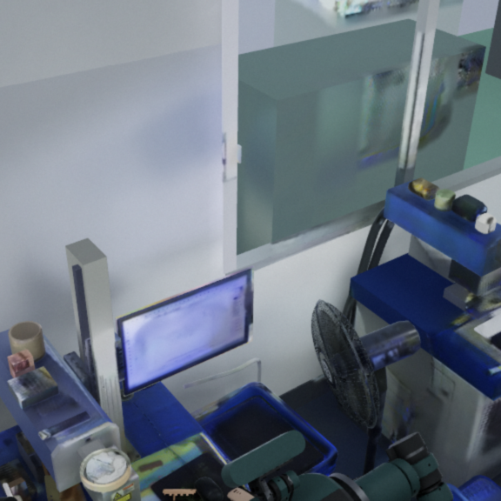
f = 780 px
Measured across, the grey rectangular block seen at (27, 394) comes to 0.1 m.
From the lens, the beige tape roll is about 2.1 m away.
